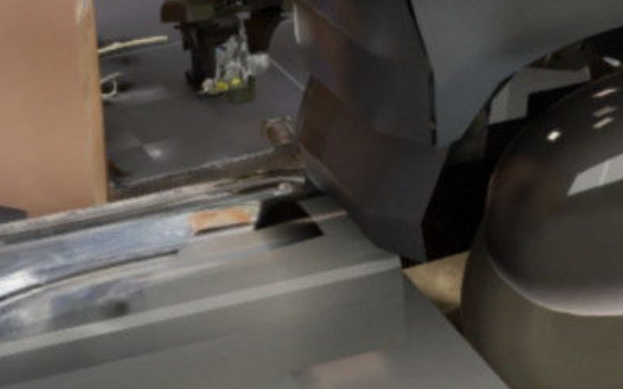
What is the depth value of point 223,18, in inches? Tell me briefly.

68.8 inches, roughly.

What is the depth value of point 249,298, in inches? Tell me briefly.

44.1 inches, roughly.

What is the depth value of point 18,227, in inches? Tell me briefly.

53.2 inches, roughly.

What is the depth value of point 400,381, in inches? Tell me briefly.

45.4 inches, roughly.

